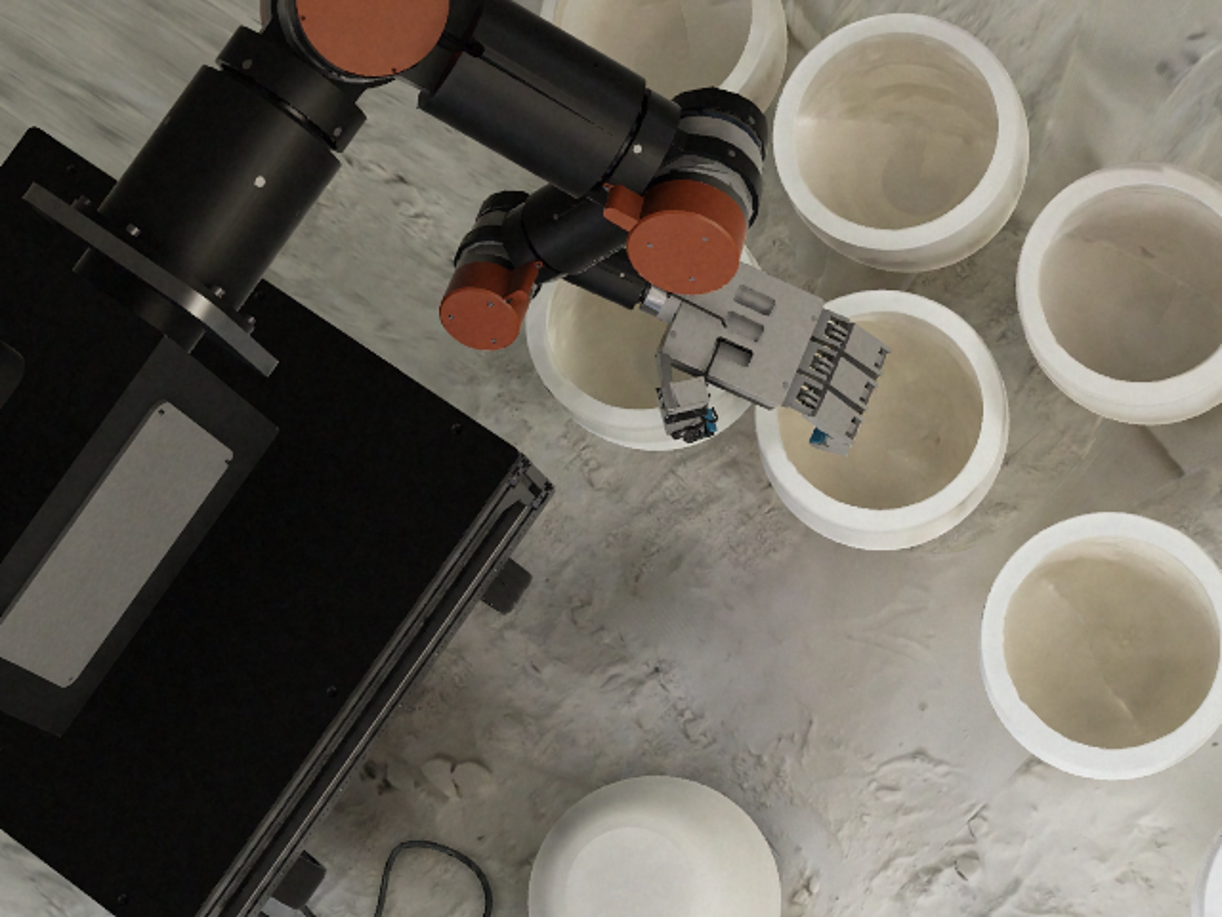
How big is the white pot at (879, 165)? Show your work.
True size ≈ 23.6 cm
Edges: (901, 13), (901, 270)
Size in the image = 270 - 13 = 257 px
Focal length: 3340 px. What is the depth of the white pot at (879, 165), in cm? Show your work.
Depth = focal length × true size / size in the image = 3340 × 23.6 / 257 = 306.7 cm
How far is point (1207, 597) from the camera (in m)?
2.912
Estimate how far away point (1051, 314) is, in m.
3.039
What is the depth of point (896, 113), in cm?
318.3
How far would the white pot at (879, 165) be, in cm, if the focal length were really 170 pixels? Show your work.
Depth = focal length × true size / size in the image = 170 × 23.6 / 257 = 15.6 cm
